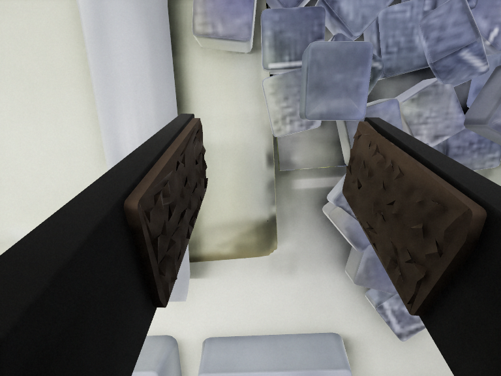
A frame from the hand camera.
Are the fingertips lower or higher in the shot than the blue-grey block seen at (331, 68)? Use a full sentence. The fingertips are lower in the shot.
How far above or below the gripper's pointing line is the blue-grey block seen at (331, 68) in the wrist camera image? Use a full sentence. In the end effector frame, the vertical misalignment between the approach axis and the blue-grey block seen at (331, 68) is 2 cm up.
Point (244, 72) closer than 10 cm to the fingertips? yes
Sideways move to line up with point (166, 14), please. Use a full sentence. Centering the tool tip on point (166, 14) calls for a sideways translation of 5 cm left.
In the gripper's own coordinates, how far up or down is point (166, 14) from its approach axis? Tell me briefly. Move 4 cm up.
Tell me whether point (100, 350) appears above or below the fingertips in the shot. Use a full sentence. In the shot, point (100, 350) is below the fingertips.
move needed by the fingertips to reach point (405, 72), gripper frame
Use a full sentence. The end effector reaches point (405, 72) with its fingertips after moving 6 cm right, 2 cm up and 6 cm forward.
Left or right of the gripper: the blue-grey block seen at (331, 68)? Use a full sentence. To grasp the blue-grey block seen at (331, 68), the jaws have to slide right.
